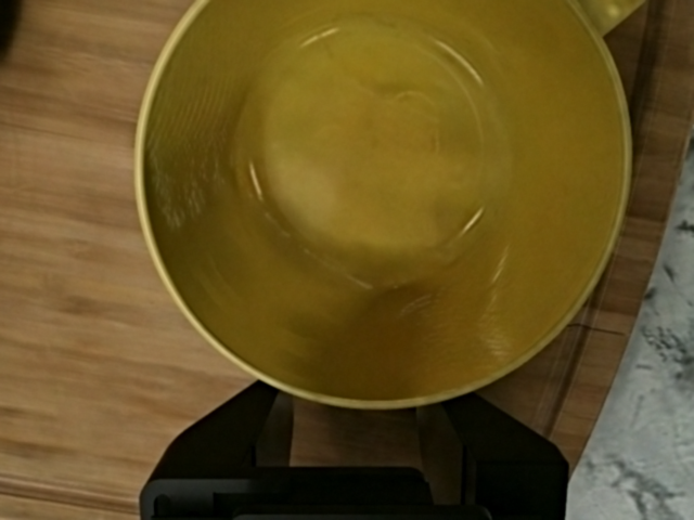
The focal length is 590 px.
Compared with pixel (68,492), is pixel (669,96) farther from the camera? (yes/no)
no

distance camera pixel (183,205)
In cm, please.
15.0

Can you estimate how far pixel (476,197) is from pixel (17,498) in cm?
22.3

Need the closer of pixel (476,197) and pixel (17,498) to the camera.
pixel (476,197)

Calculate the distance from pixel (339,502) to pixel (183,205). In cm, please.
8.1

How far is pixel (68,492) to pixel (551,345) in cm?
20.7

